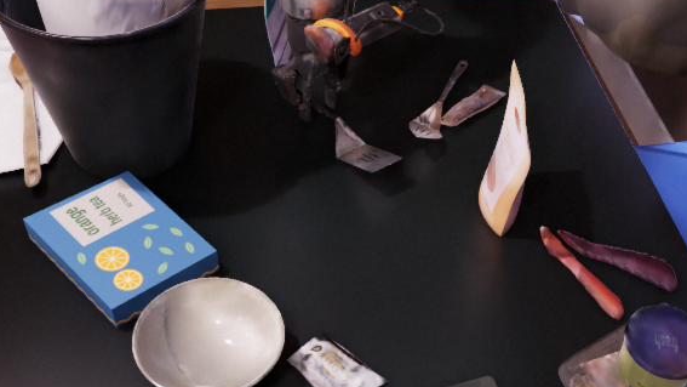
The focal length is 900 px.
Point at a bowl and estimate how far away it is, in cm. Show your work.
Location: (215, 318)
Edge pixels: (132, 339), (284, 339)
Size in the image = 284 - 132 = 152 px
True size ≈ 17.0 cm
Distance = focal length × true size / size in the image = 900 × 17.0 / 152 = 100.7 cm
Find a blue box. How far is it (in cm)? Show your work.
Location: (121, 233)
Edge pixels: (76, 287), (163, 203)
Size in the image = √((163 - 76)² + (287 - 203)²) = 121 px
True size ≈ 15.4 cm
Distance = focal length × true size / size in the image = 900 × 15.4 / 121 = 114.5 cm
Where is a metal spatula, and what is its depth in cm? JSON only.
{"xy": [355, 149], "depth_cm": 131.1}
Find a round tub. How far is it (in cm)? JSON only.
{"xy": [662, 333], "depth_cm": 99.0}
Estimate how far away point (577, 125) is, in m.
1.388
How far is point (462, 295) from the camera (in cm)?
116.3
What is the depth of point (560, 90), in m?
1.438
